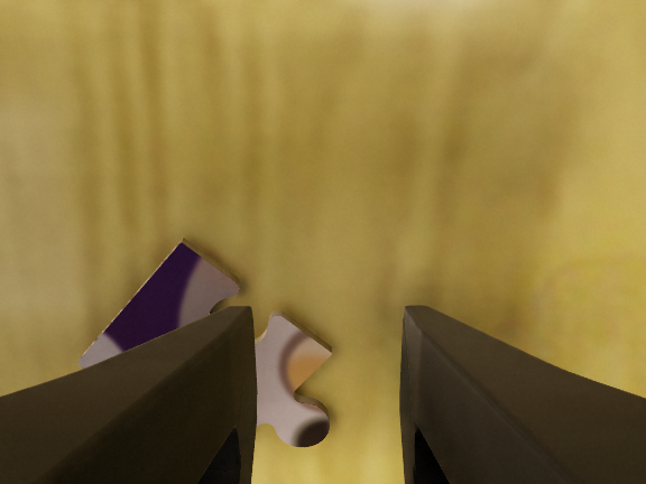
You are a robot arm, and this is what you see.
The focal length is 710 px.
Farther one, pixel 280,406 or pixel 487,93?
Between pixel 280,406 and pixel 487,93, the object deeper in the scene is pixel 280,406.

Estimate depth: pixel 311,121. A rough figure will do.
The z-distance from the camera to pixel 311,121 is 10cm.

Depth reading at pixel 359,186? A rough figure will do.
In camera coordinates, pixel 359,186 has a depth of 11cm.

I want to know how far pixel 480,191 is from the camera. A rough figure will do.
Pixel 480,191 has a depth from the camera of 11cm.

